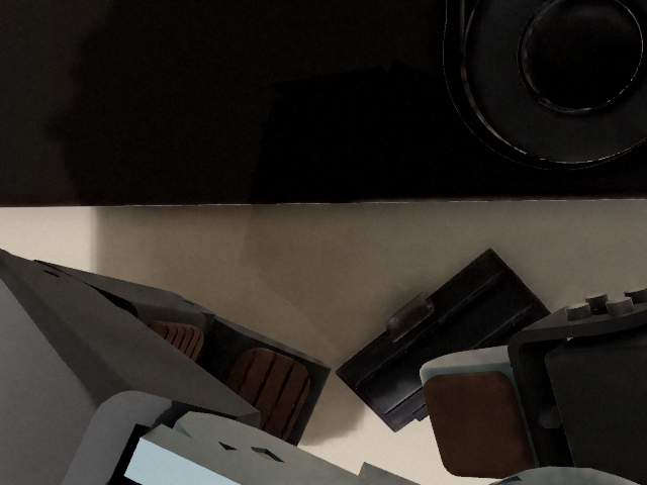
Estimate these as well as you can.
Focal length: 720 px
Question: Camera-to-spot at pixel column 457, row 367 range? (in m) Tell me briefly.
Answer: It's about 0.131 metres away.

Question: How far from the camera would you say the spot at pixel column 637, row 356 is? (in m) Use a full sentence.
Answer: The spot at pixel column 637, row 356 sits about 0.105 metres away.

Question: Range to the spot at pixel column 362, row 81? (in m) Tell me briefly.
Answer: Looks like 0.164 metres.

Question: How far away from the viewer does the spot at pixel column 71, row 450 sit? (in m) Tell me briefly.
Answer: About 0.049 metres.

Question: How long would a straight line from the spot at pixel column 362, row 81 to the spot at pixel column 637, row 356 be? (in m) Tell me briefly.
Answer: Approximately 0.088 metres.

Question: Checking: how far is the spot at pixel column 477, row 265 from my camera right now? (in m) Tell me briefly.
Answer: It's about 0.180 metres away.

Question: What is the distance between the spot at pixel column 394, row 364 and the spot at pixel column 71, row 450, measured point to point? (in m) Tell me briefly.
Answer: ~0.149 metres

